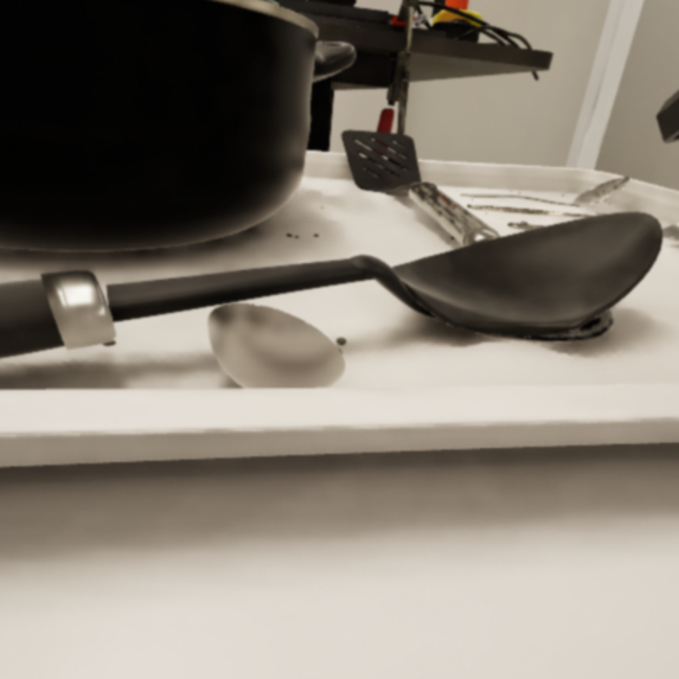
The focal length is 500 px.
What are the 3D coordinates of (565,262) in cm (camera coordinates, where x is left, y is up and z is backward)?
(-9.7, 3.3, -21.2)

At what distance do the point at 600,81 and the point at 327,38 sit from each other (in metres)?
1.236

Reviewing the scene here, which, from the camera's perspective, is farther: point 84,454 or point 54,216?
point 54,216

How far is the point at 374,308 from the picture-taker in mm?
197

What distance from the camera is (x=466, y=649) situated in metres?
0.083

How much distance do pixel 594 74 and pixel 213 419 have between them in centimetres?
178.4

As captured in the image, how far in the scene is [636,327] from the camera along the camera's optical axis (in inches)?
8.01

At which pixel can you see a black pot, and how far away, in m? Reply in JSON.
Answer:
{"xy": [66, 93], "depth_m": 0.175}

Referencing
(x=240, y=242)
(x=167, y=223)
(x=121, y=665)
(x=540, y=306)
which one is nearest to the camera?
(x=121, y=665)

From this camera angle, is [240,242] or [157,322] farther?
[240,242]

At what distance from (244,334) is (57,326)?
45 mm

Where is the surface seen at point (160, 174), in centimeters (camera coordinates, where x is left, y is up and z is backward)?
(7.2, 6.7, -20.1)

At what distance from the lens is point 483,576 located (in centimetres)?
9.6

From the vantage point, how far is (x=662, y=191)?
445 millimetres

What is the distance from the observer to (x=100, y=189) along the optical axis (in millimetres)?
194

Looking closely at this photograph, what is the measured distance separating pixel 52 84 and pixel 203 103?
0.174ft

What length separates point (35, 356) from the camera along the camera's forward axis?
0.142 metres

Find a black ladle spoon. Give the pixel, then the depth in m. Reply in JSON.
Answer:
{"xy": [494, 298], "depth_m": 0.202}

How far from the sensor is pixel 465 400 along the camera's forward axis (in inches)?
4.00
